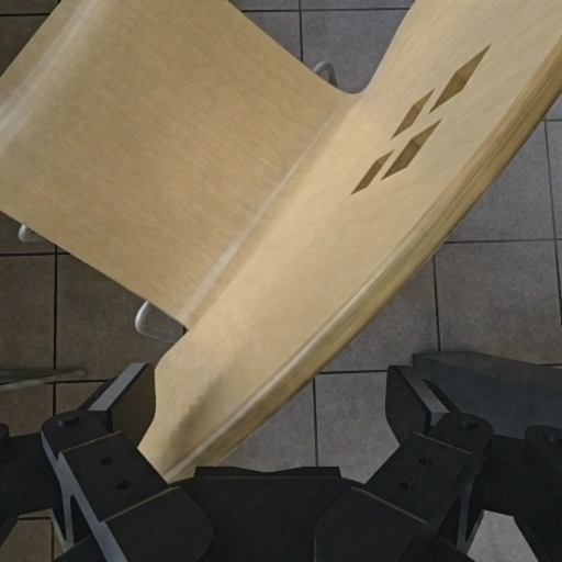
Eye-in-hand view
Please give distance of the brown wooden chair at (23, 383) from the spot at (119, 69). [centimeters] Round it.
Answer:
Roughly 60 centimeters.
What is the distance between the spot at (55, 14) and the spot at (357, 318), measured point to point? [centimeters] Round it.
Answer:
Roughly 64 centimeters.
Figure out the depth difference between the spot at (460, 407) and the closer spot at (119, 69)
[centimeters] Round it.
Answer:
Roughly 19 centimeters.
